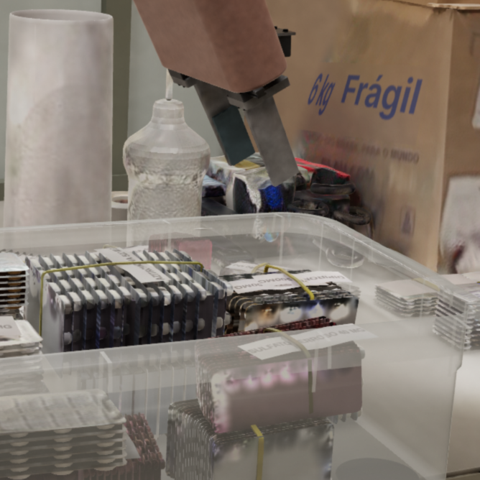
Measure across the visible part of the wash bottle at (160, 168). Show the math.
Actual span ≈ 7.4 cm
Endpoints: (126, 171), (209, 166)
Span in pixels = √((209 - 126)² + (171 - 166)²) = 83 px
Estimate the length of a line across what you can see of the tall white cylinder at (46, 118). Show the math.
Actual span ≈ 9.1 cm
Endpoints: (6, 118), (112, 119)
Span in pixels = √((112 - 6)² + (119 - 118)²) = 106 px
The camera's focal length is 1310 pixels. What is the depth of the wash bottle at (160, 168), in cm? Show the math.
Distance from the camera = focal length × actual span / span in pixels = 1310 × 7.4 / 83 = 116.8 cm
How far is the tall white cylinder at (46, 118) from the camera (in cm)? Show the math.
Distance from the camera = focal length × actual span / span in pixels = 1310 × 9.1 / 106 = 112.5 cm
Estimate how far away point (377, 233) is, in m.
1.259
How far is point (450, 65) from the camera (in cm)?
113.1
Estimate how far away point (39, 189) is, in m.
1.129
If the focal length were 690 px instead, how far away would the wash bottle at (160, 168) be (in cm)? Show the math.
Distance from the camera = focal length × actual span / span in pixels = 690 × 7.4 / 83 = 61.5 cm
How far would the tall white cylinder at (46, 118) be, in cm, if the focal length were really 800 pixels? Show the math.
Distance from the camera = focal length × actual span / span in pixels = 800 × 9.1 / 106 = 68.7 cm
